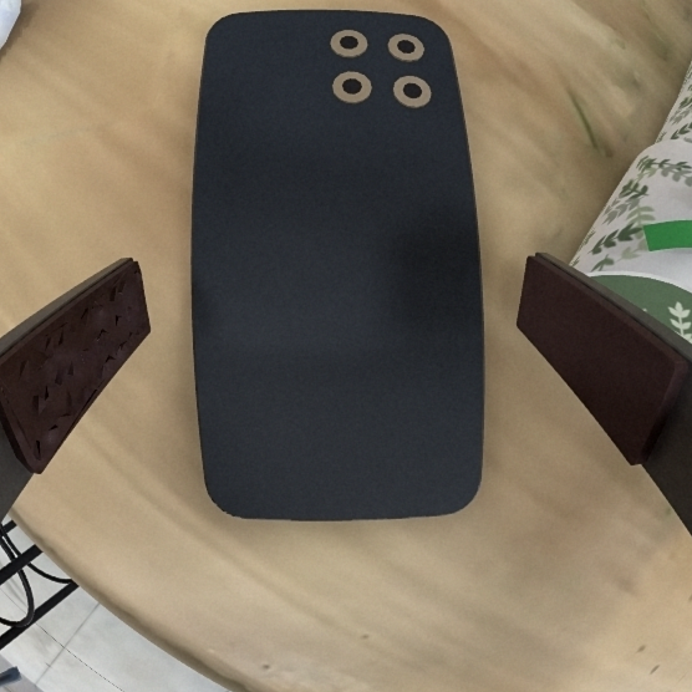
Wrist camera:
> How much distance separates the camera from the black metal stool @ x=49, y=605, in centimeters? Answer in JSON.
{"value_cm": 63.8}
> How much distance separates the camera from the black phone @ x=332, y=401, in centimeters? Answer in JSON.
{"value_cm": 11.5}
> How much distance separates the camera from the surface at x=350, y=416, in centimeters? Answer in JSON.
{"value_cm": 11.6}
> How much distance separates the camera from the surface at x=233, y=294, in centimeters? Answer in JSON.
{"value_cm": 11.3}
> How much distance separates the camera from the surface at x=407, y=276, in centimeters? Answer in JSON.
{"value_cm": 11.4}
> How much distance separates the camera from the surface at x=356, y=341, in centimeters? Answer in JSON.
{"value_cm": 11.5}
